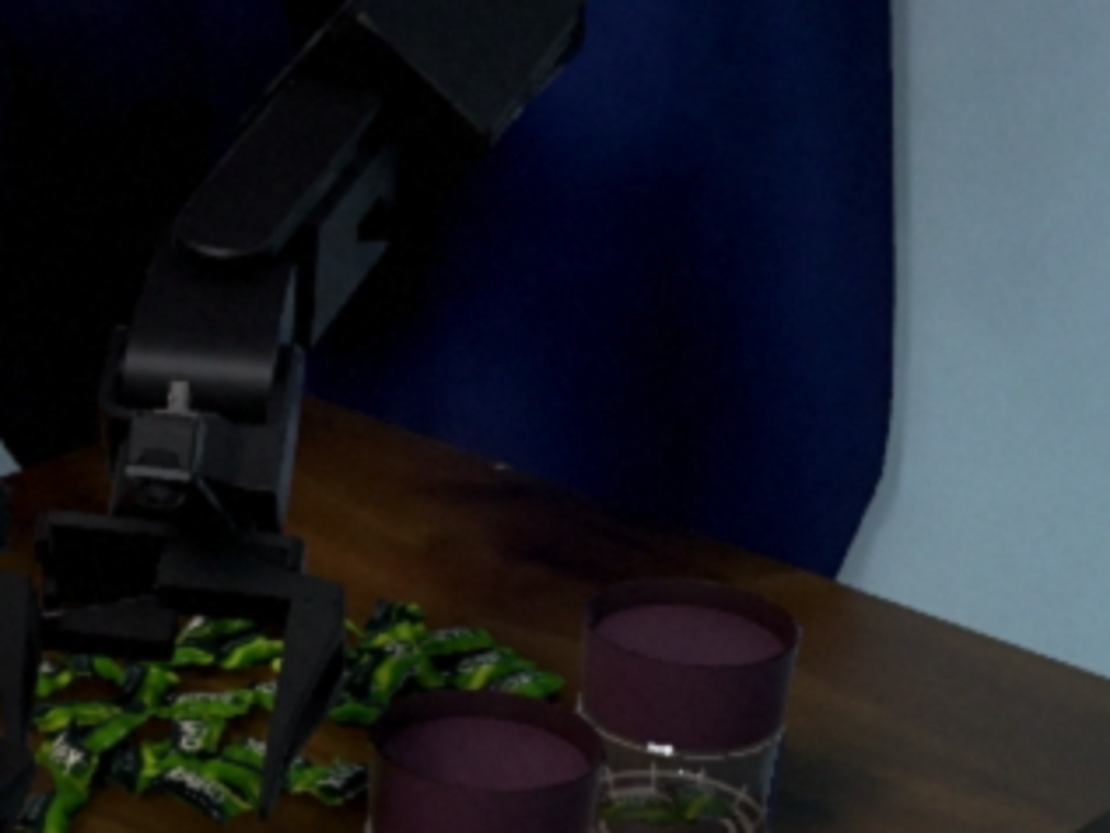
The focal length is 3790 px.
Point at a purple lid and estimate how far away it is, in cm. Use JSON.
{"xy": [509, 789], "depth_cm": 148.8}
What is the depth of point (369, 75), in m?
1.621
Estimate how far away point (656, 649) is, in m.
1.624
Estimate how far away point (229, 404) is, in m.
1.473
